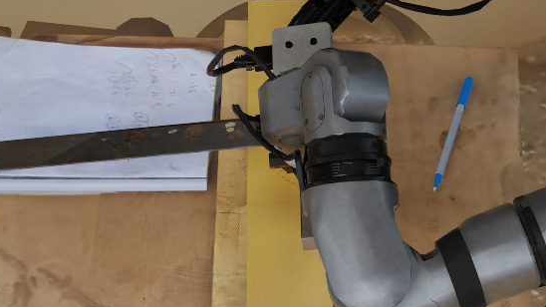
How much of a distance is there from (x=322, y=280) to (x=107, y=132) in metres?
0.246

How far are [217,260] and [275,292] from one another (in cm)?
8.7

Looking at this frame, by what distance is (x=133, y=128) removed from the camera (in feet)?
6.947

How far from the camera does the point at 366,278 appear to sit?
66.93 inches

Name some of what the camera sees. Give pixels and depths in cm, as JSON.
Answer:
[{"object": "dark steel try square", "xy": [78, 146], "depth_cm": 201.8}, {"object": "pen", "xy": [449, 137], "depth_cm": 210.8}]

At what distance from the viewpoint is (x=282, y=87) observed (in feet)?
5.819

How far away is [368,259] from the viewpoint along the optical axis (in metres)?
1.702

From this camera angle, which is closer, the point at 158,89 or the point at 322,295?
the point at 322,295

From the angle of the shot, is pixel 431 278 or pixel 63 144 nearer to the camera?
pixel 431 278

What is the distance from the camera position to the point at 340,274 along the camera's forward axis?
1.706 metres

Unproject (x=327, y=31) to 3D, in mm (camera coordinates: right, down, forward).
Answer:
(43, -97, 1894)

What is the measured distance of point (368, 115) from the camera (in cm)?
174.2

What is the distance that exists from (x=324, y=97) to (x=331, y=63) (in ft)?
0.085

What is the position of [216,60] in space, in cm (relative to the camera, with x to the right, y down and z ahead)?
(-4.3, -7.1, 182.7)

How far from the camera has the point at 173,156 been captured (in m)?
2.088

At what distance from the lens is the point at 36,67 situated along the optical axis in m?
2.177

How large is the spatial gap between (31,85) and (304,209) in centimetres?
49.9

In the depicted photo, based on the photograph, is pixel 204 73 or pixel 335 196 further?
pixel 204 73
